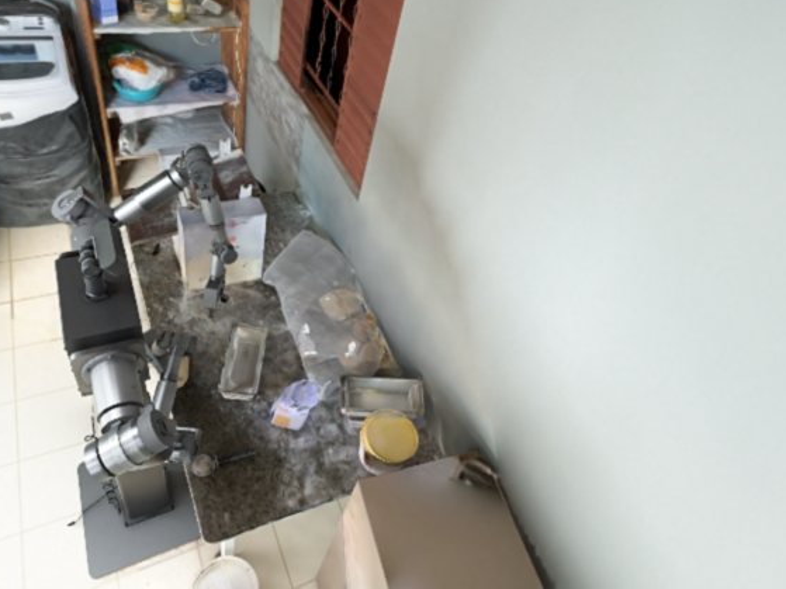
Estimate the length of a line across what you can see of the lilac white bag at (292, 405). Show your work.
Real size ≈ 18.9 cm
Opposite edges: (280, 425), (310, 379)
Apparent size = √((310 − 280)² + (425 − 379)²) = 55 px
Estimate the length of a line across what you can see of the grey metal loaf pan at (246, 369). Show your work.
Real size ≈ 13.3 cm
Opposite edges: (225, 358), (261, 364)
Apparent size = √((261 − 225)² + (364 − 358)²) = 36 px
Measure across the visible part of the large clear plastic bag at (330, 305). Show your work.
Real size ≈ 29.9 cm
Opposite edges: (287, 326), (355, 294)
Apparent size = √((355 − 287)² + (326 − 294)²) = 75 px
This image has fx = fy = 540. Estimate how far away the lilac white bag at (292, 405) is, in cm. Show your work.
Distance = focal length × real size ÷ apparent size = 540 × 18.9 ÷ 55 = 185.6 cm
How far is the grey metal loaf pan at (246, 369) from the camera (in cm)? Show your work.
Distance = focal length × real size ÷ apparent size = 540 × 13.3 ÷ 36 = 199.5 cm
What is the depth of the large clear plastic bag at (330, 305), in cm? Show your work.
Distance = focal length × real size ÷ apparent size = 540 × 29.9 ÷ 75 = 215.3 cm
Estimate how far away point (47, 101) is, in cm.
278.0
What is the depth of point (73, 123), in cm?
290.0
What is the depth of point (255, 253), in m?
2.192
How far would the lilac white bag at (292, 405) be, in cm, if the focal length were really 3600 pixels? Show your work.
Distance = focal length × real size ÷ apparent size = 3600 × 18.9 ÷ 55 = 1237.1 cm
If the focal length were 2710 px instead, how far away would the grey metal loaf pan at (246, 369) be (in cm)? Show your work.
Distance = focal length × real size ÷ apparent size = 2710 × 13.3 ÷ 36 = 1001.2 cm
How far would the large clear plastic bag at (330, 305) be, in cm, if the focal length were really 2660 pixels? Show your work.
Distance = focal length × real size ÷ apparent size = 2660 × 29.9 ÷ 75 = 1060.5 cm
